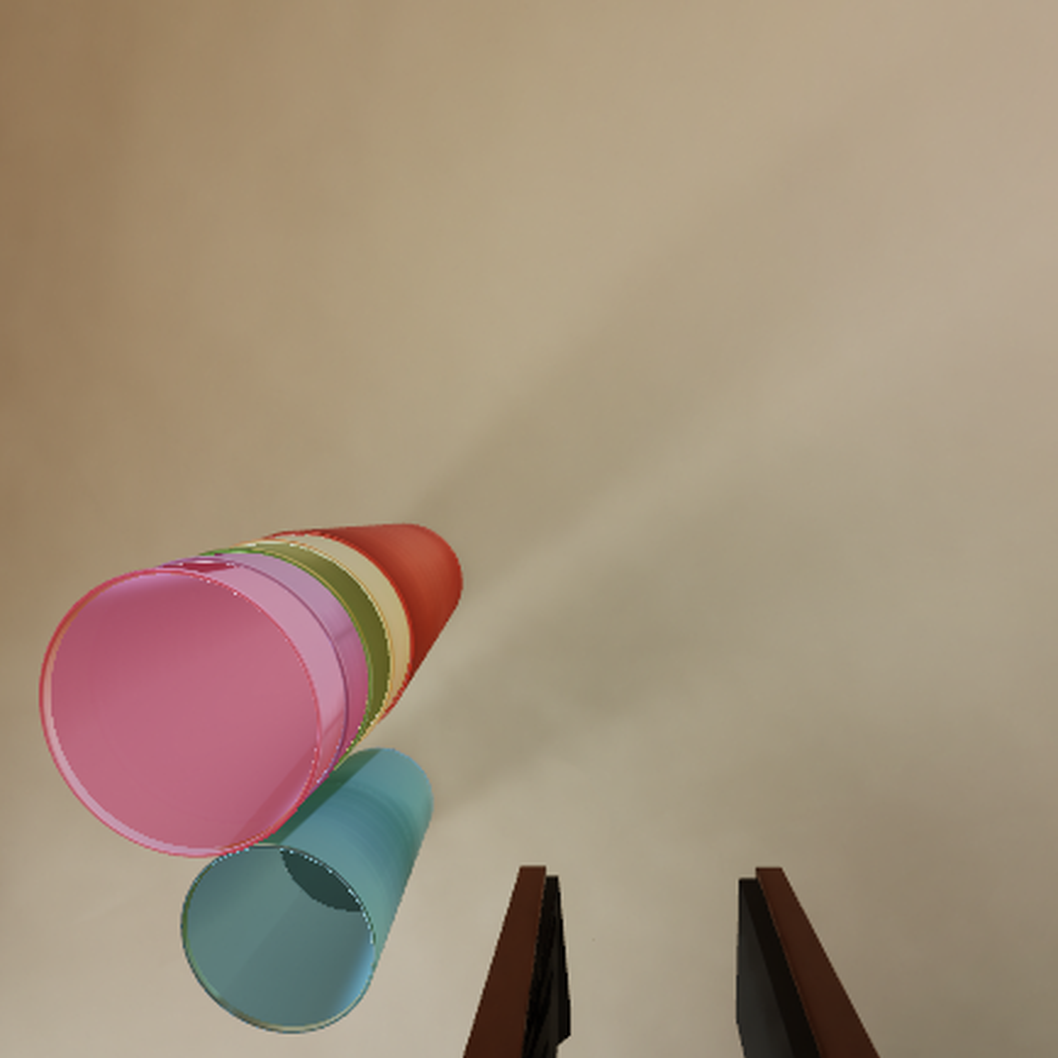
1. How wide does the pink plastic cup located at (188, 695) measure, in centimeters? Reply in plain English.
I'd put it at 7.8 centimetres.
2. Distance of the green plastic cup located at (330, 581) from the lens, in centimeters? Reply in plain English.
Looks like 15.7 centimetres.
